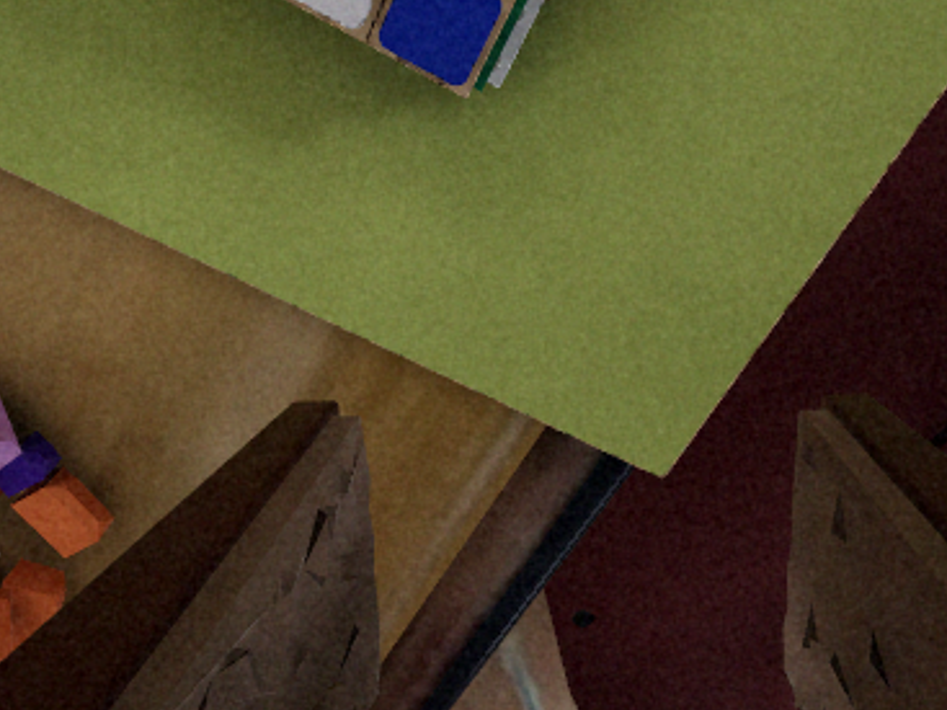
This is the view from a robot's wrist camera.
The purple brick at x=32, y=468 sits 16 centimeters from the gripper's fingertips.
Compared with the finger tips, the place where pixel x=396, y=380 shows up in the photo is higher.
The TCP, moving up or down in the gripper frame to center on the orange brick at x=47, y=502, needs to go 5 centimeters down.
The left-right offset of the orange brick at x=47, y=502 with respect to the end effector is 11 centimeters to the left.
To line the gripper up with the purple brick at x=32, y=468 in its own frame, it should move 11 centimeters to the left and 4 centimeters down.
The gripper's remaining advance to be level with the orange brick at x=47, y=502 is 11 centimeters.
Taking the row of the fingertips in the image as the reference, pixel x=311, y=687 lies below it.
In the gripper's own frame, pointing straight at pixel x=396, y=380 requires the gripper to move down.
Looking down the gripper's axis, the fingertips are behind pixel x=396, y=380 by 11 centimeters.
